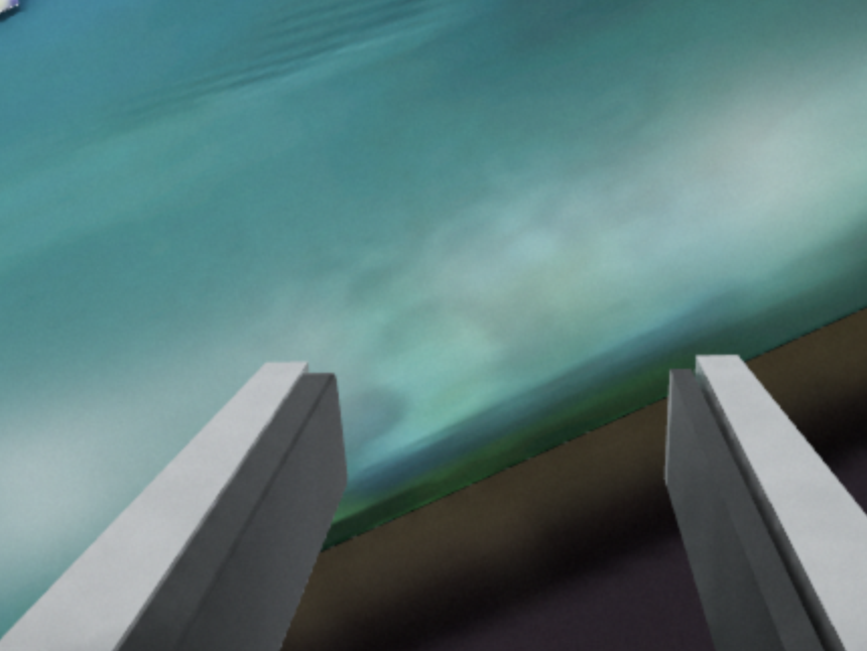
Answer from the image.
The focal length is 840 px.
The horizontal and vertical correction to target the spot at pixel (492,47) is 0.3 inches left and 1.3 inches up.
The horizontal and vertical correction to target the spot at pixel (117,127) is 4.3 inches left and 0.5 inches up.
